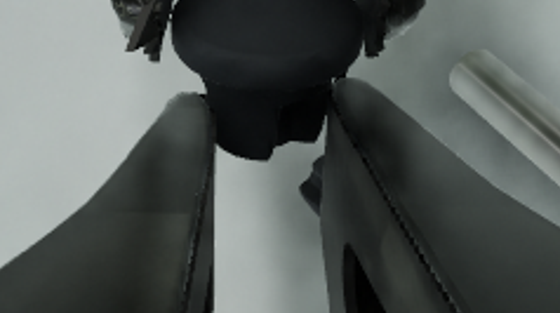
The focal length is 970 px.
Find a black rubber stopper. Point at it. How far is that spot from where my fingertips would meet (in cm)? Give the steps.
Where the fingertips would meet: pixel (267, 132), depth ≈ 10.4 cm
Black rubber stopper: pixel (257, 41), depth ≈ 9.0 cm
Forward = object depth - fingertip depth = 9.0 - 10.4 = -1.4 cm
Right of the fingertips ≈ -0.2 cm
Down from the fingertips ≈ -0.9 cm
Distance = √(forward² + right² + down²) = √((-1.4)² + (-0.2)² + (-0.9)²) = 1.7 cm
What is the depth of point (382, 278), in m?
0.071
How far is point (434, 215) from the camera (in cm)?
6.4
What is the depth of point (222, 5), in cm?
9.6
